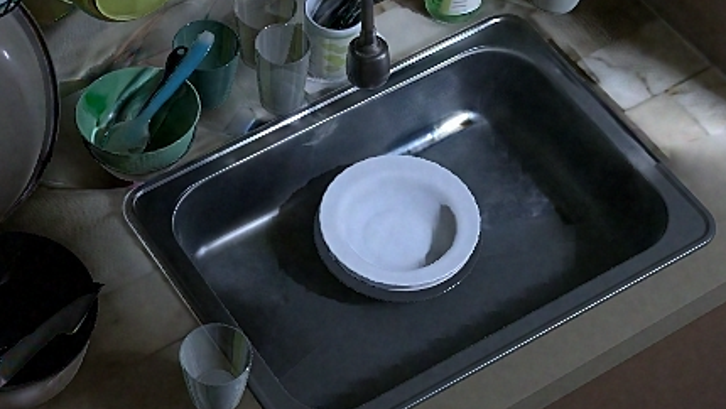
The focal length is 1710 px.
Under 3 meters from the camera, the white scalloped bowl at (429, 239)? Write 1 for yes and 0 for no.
1

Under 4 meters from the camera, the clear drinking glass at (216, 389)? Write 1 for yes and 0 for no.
1

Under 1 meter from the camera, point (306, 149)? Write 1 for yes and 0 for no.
0

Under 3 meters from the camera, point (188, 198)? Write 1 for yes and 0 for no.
1

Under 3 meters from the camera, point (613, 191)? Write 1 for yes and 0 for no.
1

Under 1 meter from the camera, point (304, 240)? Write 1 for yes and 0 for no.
0

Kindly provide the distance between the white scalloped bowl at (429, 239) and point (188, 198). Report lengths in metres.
0.32 meters

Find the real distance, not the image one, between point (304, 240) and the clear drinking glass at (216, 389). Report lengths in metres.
0.41 meters

